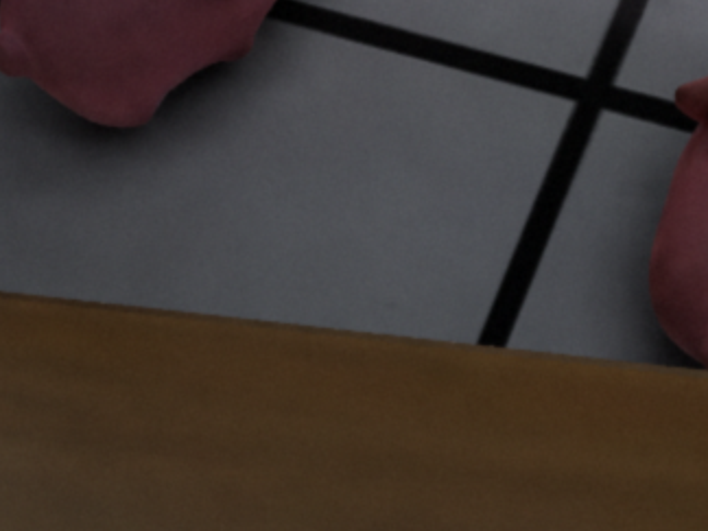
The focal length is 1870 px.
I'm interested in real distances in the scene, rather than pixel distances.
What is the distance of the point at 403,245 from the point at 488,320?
18 mm

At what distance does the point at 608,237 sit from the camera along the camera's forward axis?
0.265 metres

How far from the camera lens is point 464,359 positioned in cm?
8.7

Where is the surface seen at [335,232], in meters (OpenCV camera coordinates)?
(-0.003, -0.005, 0.274)

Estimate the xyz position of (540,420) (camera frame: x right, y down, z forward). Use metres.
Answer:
(0.009, 0.007, 0.085)

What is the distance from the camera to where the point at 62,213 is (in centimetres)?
28.5

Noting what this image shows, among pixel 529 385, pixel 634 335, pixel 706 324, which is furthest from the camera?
pixel 634 335

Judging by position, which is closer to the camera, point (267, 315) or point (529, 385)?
point (529, 385)

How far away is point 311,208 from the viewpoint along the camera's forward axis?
277mm

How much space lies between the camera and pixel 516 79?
279 mm

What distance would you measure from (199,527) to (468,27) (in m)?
0.205

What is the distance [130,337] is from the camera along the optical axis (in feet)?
0.299

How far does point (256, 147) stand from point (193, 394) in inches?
7.69

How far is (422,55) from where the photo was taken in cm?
28.4

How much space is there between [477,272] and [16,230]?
7.2 centimetres

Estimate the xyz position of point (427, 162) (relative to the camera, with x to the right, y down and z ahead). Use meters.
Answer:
(0.011, -0.015, 0.276)

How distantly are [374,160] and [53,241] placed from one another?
5.0 centimetres

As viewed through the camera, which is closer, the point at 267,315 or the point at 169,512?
the point at 169,512

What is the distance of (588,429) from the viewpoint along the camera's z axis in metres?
0.085

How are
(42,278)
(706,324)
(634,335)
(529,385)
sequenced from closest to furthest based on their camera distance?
(529,385) < (706,324) < (634,335) < (42,278)

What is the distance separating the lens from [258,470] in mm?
87

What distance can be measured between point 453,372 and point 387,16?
0.206 m
